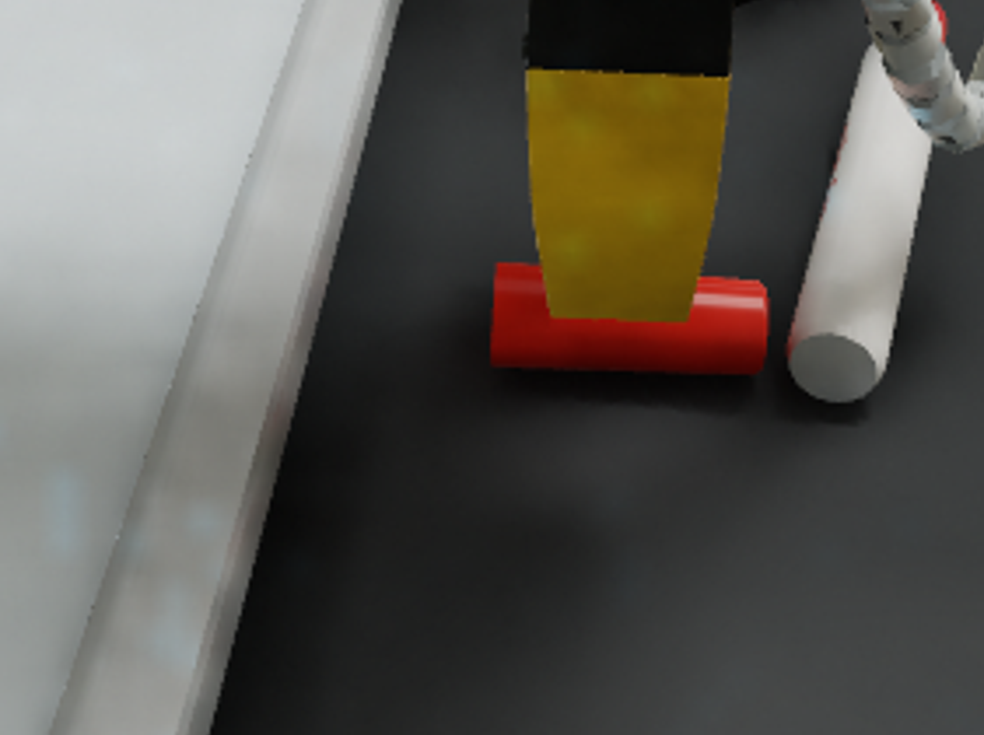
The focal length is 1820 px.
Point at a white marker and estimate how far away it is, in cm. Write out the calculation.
Location: (838, 351)
Endpoints: (822, 215), (913, 237)
Apparent span = √((913 − 822)² + (237 − 215)²) = 94 px
True span ≈ 1.6 cm
Depth = focal length × true span ÷ apparent span = 1820 × 1.6 ÷ 94 = 31.0 cm
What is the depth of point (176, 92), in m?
0.34
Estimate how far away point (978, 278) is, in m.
0.32
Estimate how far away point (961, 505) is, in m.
0.28
